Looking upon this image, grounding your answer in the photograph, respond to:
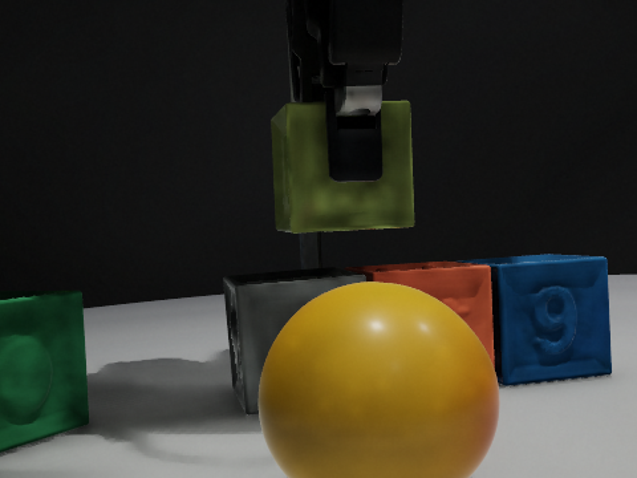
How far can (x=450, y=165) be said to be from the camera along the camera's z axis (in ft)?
4.00

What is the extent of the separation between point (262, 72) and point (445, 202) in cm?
34.8

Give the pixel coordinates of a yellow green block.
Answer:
[347,201]

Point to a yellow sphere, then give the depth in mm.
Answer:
[393, 413], 175 mm

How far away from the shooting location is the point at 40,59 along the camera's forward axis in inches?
39.88

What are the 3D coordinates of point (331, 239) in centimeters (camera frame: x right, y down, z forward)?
(1.9, 0.1, 114.9)

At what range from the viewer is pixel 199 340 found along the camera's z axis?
0.55m

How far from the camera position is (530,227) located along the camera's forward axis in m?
1.27

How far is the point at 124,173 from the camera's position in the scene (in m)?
1.05

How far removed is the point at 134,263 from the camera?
105.3 centimetres

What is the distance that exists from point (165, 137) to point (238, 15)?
0.672ft

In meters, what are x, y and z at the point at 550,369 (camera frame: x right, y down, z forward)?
(0.103, 0.058, 0.342)

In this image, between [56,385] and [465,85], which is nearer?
[56,385]

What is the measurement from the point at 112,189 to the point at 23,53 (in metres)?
0.20

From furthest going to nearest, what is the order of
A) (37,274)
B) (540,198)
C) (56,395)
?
(540,198)
(37,274)
(56,395)

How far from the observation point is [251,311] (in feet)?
1.03

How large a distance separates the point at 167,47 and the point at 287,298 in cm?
82.8

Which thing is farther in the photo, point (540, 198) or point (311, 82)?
point (540, 198)

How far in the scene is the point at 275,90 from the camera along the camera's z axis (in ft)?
3.68
